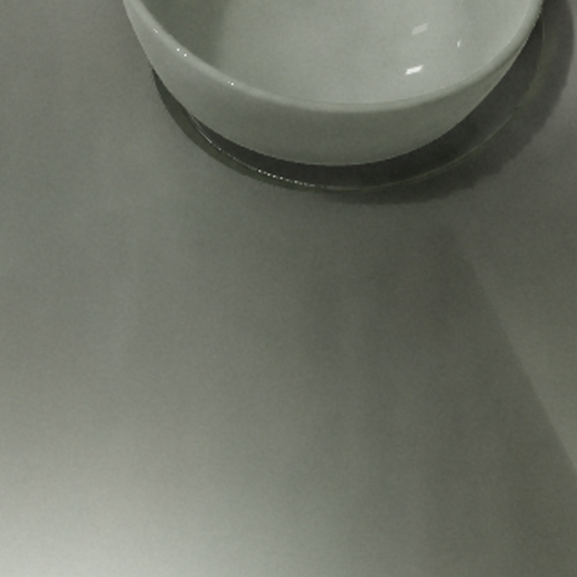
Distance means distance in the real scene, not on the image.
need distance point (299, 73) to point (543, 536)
0.159 metres.
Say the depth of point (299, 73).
0.377 metres.
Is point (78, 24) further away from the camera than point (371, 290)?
Yes.
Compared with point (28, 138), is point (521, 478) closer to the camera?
Yes.
